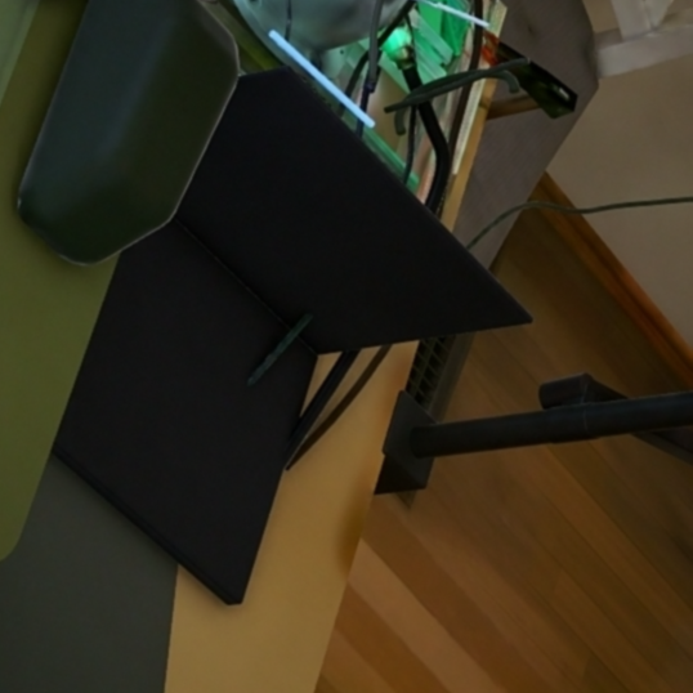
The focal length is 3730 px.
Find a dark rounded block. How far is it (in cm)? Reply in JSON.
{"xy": [148, 129], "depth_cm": 245.6}
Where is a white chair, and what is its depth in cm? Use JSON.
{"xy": [633, 40], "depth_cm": 372.3}
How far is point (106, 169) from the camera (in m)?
2.441
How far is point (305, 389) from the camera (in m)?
2.872
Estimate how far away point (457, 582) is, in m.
4.279
